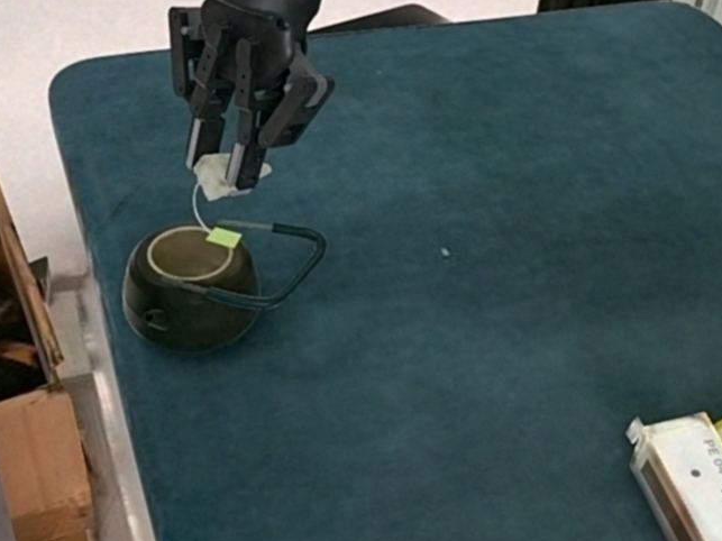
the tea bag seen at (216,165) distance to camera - 705 millimetres
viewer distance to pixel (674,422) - 641 millimetres
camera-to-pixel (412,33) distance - 1079 millimetres
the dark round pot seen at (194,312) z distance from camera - 688 millimetres
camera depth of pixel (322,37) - 1058 millimetres
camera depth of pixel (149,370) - 700 millimetres
